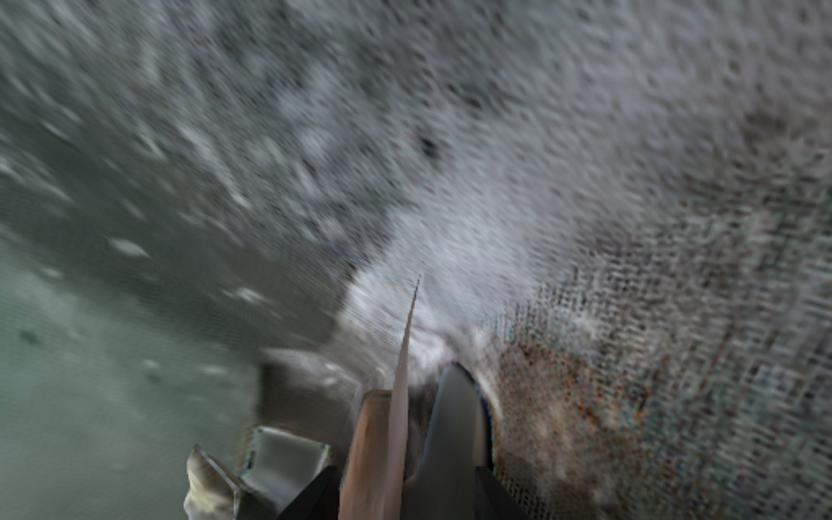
Compared with the jaws, is the orange-brown strip on the left or the right?
Answer:
Left
Compared with the jaws, is the spot at pixel column 259, row 189 on the left or the right?
Answer:
Left
Compared with the jaws, is the spot at pixel column 324, row 442 on the left or the right?
Answer:
Left
Compared with the jaws, is the spot at pixel column 153, row 199 on the left or the right?
Answer:
Left
Tool tip moves 0.096 m along its heading. Still short of the orange-brown strip afterwards? Return a boolean.
Answer:
False
